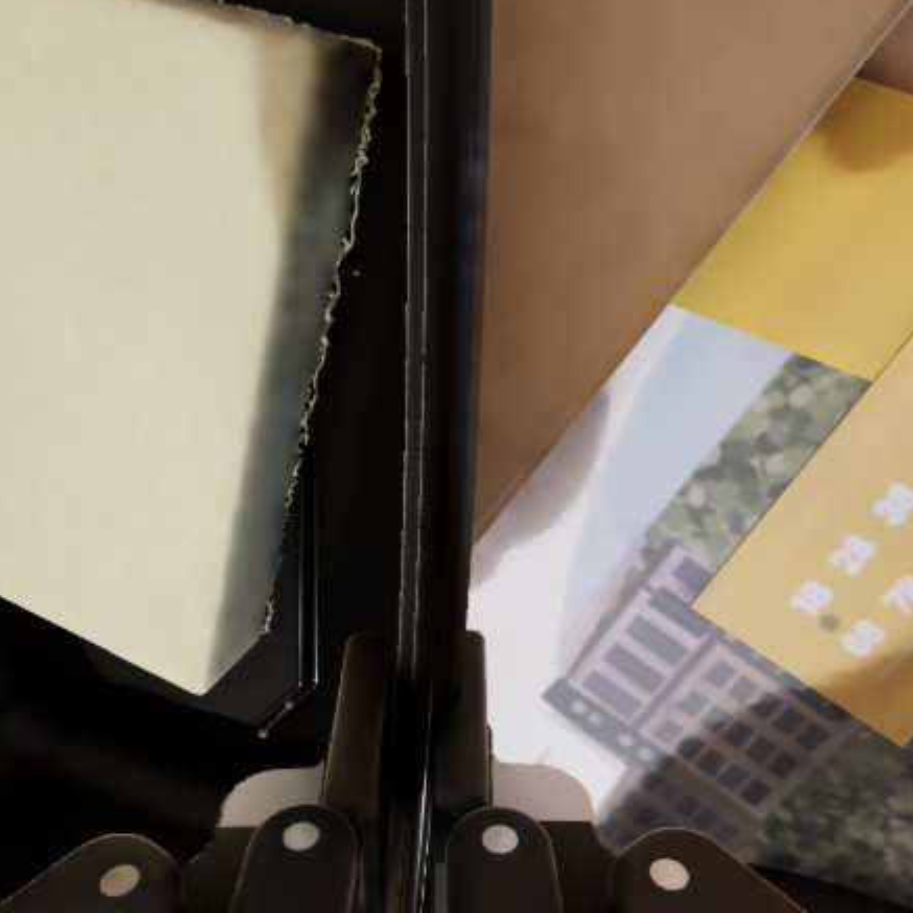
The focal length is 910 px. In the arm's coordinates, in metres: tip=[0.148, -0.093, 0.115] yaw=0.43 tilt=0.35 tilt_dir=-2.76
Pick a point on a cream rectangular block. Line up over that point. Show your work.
Cream rectangular block: pixel (130, 270)
Spot straight below the gripper: (523, 517)
Offset right in the picture: about -0.046 m
Offset up in the picture: about 0.064 m
Picture right, in the arm's axes = (cos(yaw), sin(yaw)) = (cos(0.43), sin(0.43)) = (0.909, 0.417)
Picture up, in the arm's axes = (-sin(yaw), cos(yaw)) = (-0.417, 0.909)
Move = offset right * picture right + offset up * picture up = -0.046 * (0.909, 0.417) + 0.064 * (-0.417, 0.909) = (-0.069, 0.039) m
Target = tip + move = (0.148, -0.093) + (-0.069, 0.039) = (0.079, -0.054) m
Length of the move = sqrt((-0.069)^2 + 0.039^2) = 0.079 m
Lined up already (within 0.02 m)? 0.079 >= 0.02, so no
